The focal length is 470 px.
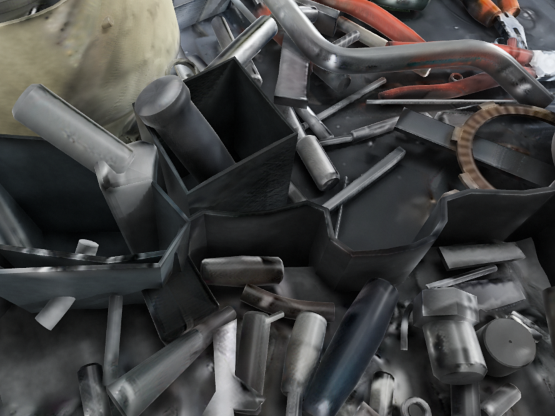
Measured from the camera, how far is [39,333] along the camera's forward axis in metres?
0.287

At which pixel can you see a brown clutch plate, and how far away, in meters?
(469,170), 0.379 meters

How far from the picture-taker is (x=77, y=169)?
0.968 feet

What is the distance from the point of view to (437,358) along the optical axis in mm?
254

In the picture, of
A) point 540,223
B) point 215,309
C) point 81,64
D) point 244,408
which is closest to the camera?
point 244,408

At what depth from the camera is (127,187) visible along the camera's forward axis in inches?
10.12

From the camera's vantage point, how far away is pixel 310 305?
0.286 metres

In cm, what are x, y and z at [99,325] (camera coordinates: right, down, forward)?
(-11.2, 7.4, 28.8)

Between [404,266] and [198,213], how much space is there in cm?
12.6

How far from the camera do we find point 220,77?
325 millimetres

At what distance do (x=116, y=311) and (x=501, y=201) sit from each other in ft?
0.773

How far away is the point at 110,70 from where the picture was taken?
1.068ft

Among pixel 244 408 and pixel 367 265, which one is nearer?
pixel 244 408

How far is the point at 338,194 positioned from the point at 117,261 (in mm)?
194

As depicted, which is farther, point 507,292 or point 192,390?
point 507,292

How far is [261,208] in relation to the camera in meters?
0.346

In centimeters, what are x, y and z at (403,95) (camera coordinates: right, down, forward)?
(11.4, -10.4, 44.1)

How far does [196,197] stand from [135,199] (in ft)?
0.117
